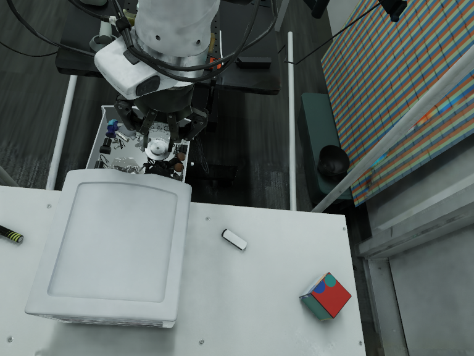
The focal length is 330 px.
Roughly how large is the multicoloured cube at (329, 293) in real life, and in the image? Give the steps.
Physical span ≈ 7.8 cm
Opposite edges: (311, 311), (340, 283)
Span in pixels = sqrt((340 - 311)^2 + (311 - 283)^2) = 40 px
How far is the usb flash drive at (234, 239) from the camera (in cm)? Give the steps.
Physical span ≈ 5.5 cm
Opposite edges: (222, 231), (246, 247)
Span in pixels = sqrt((246 - 222)^2 + (247 - 231)^2) = 29 px
Depth = focal length * physical span / span in pixels = 330 * 5.5 / 29 = 62.6 cm
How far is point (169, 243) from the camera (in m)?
0.46
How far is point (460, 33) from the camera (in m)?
1.04
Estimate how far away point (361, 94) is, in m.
1.51
